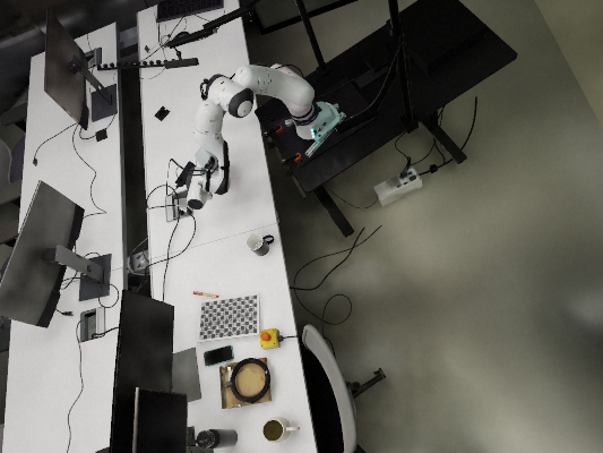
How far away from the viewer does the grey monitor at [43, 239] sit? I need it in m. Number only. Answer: 2.2
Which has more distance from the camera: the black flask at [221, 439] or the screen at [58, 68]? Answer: screen
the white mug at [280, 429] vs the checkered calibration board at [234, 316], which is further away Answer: checkered calibration board
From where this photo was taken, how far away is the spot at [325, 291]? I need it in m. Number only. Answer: 3.0
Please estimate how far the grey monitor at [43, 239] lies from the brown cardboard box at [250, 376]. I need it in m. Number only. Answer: 1.1
